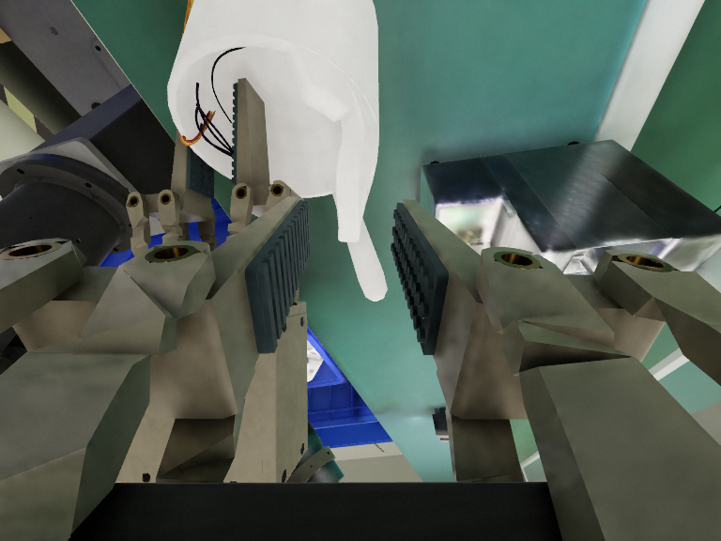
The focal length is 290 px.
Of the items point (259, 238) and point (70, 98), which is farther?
point (70, 98)

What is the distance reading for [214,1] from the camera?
10.8 centimetres

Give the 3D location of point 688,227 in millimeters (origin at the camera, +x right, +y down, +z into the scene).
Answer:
(223, -29, 195)

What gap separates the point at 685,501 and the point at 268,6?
0.148m

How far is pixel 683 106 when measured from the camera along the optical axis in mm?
290

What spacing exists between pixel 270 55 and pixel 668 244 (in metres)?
0.279

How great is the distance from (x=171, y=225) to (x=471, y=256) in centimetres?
14.6

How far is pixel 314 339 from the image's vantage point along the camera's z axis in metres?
0.707

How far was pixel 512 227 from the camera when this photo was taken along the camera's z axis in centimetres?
23.6

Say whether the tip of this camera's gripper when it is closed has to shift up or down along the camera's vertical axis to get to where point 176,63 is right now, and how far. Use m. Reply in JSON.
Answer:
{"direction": "up", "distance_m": 0.063}

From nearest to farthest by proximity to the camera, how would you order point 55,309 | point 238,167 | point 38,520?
point 38,520 → point 55,309 → point 238,167

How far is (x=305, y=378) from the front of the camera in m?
0.158

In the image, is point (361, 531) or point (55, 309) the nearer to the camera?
point (361, 531)

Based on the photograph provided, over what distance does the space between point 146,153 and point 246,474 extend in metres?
0.459

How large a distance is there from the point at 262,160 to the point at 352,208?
73 millimetres

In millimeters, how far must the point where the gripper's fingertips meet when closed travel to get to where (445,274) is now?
56

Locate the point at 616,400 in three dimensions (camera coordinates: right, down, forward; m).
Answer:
(0.017, 0.009, 0.019)

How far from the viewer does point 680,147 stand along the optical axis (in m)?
0.323

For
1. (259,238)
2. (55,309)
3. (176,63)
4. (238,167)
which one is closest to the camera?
(55,309)

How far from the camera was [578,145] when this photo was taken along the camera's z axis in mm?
277

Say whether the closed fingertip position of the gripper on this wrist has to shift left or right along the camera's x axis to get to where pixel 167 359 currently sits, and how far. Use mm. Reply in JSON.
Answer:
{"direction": "left", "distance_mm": 24}

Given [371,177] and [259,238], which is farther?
[371,177]

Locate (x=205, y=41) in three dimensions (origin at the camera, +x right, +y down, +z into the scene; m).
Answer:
(-0.055, -0.080, 0.101)

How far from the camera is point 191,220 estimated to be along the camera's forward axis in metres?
0.166

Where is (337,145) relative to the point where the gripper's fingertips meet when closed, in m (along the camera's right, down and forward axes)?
(-0.011, -0.065, 0.081)

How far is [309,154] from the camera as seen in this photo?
7.48 inches

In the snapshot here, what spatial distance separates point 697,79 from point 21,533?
1.527 ft
